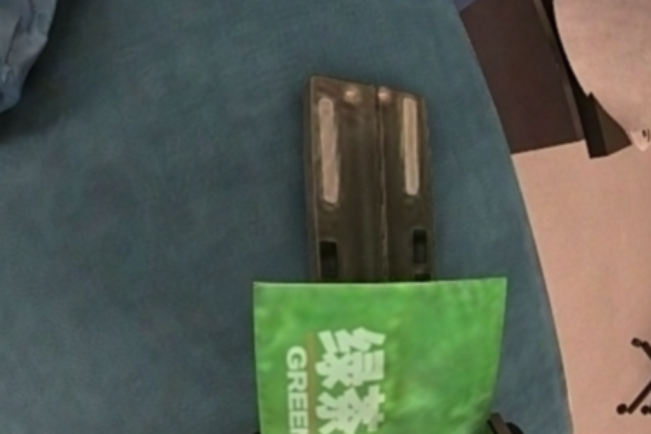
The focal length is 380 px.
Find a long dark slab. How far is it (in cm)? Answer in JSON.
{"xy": [362, 145], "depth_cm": 16.3}
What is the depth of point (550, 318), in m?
0.23
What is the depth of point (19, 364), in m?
0.11
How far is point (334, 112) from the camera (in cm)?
15.9
